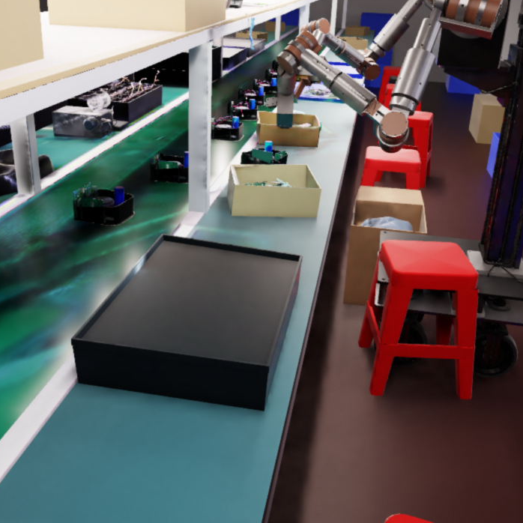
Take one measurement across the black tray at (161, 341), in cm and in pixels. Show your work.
True span ≈ 29.7 cm
Opposite edges: (99, 305), (286, 333)
Apparent span = √((286 − 99)² + (333 − 305)²) = 189 px
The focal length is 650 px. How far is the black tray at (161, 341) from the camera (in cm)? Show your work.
Distance from the camera = focal length × true span / apparent span = 650 × 29.7 / 189 = 102.1 cm
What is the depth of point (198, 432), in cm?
86.7
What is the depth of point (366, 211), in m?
3.029
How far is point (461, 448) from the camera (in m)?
1.993
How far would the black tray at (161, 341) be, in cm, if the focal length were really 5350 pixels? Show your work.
Distance from the camera = focal length × true span / apparent span = 5350 × 29.7 / 189 = 840.7 cm
